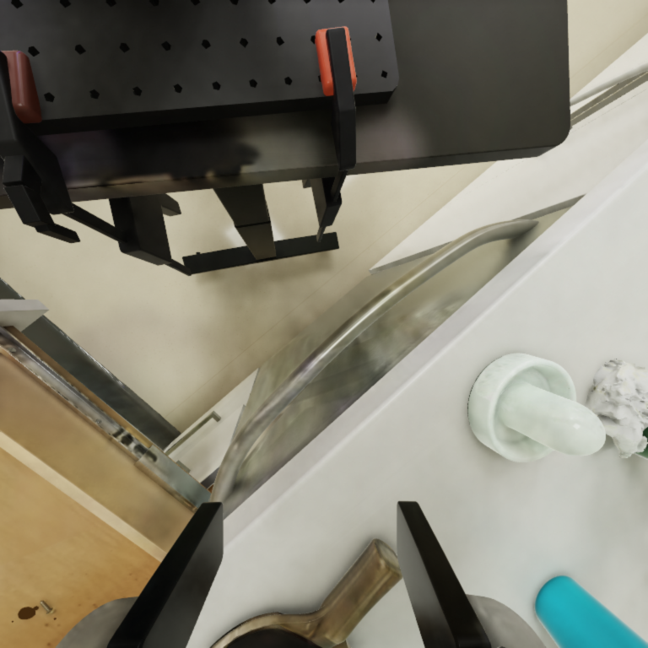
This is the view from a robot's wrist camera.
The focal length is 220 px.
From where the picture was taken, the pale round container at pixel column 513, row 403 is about 204 millimeters away.
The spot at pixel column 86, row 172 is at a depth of 158 millimeters.
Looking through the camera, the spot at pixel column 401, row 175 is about 1062 millimeters away.
